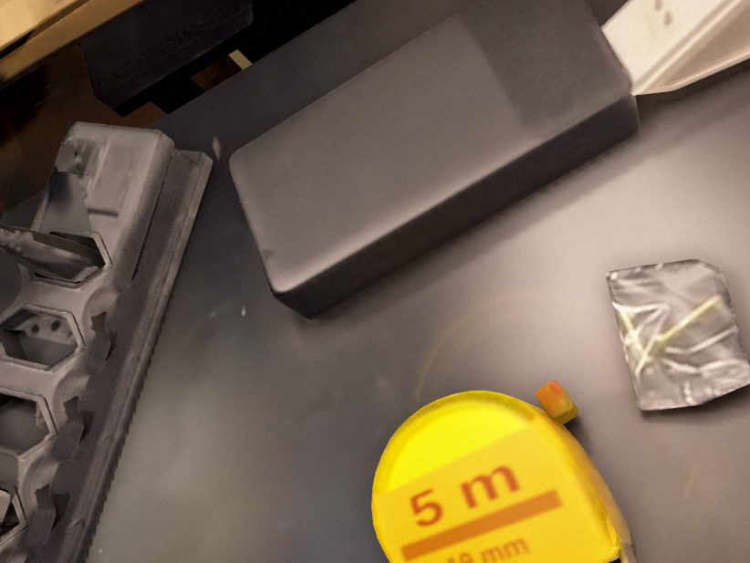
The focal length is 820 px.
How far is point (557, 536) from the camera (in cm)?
23.6
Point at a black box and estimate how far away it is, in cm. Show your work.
Pixel: (406, 129)
Endpoints: (253, 240), (605, 38)
Span in pixels = sqrt((605 - 253)^2 + (240 - 38)^2) = 406 px
Real span: about 14.7 cm
Depth = focal length * real span / span in pixels = 820 * 14.7 / 406 = 29.7 cm
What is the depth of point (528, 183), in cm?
30.1
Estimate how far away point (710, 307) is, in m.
0.271
